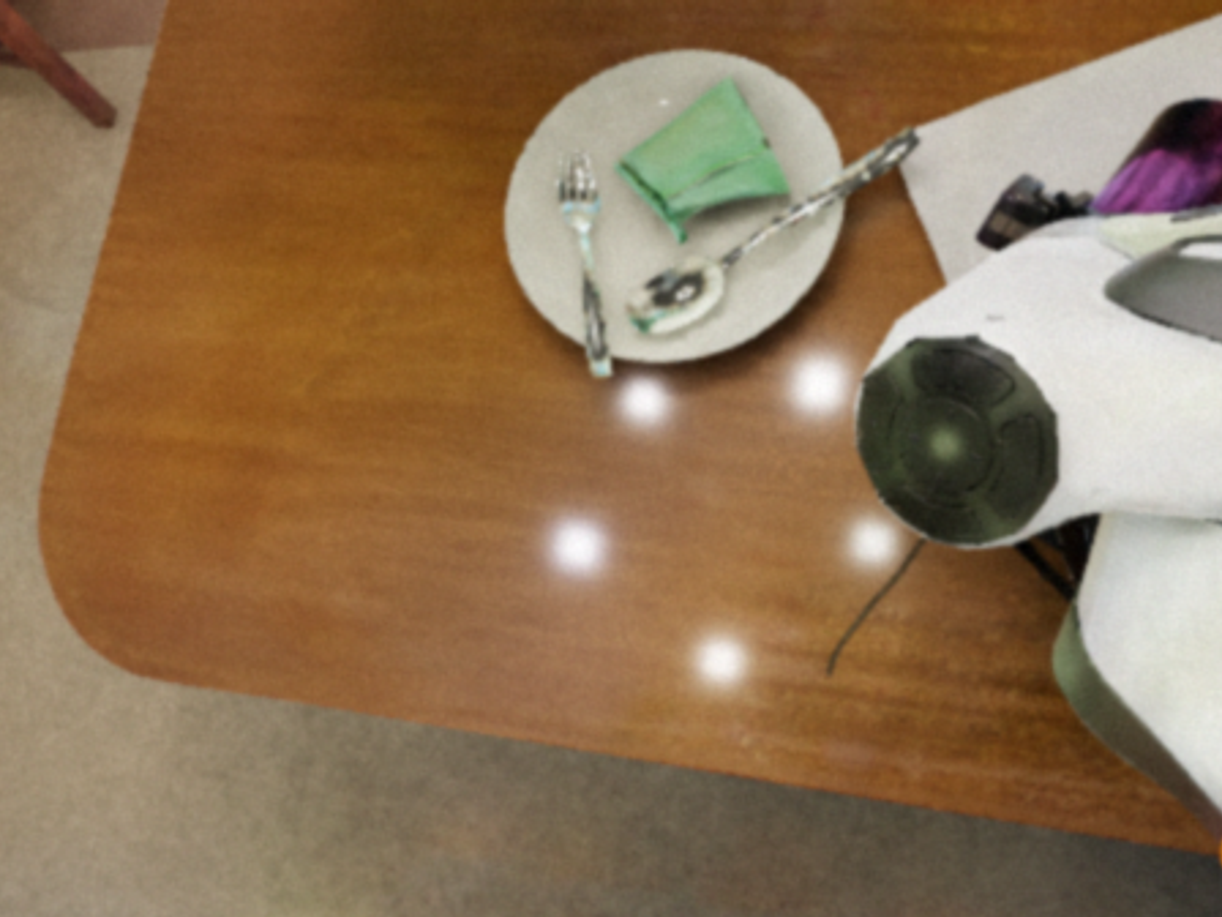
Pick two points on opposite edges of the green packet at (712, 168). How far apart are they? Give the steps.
Physical size ≈ 8.7 cm
Edges: (657, 210), (762, 131)
Size in pixels = sqrt((762 - 657)^2 + (210 - 131)^2) = 131 px
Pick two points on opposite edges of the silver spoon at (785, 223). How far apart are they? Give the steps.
Physical size ≈ 20.7 cm
Edges: (632, 326), (918, 135)
Size in pixels = sqrt((918 - 632)^2 + (326 - 135)^2) = 344 px
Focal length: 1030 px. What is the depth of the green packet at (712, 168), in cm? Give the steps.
Distance from the camera = focal length * physical size / size in pixels = 1030 * 8.7 / 131 = 68.4 cm
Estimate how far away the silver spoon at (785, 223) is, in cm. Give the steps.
Distance from the camera = focal length * physical size / size in pixels = 1030 * 20.7 / 344 = 62.0 cm
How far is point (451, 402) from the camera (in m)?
0.70
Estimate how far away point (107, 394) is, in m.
0.76
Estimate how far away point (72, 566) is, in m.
0.73
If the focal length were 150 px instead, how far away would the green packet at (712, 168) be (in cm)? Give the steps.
Distance from the camera = focal length * physical size / size in pixels = 150 * 8.7 / 131 = 10.0 cm
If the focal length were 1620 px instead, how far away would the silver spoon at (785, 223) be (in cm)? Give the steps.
Distance from the camera = focal length * physical size / size in pixels = 1620 * 20.7 / 344 = 97.5 cm
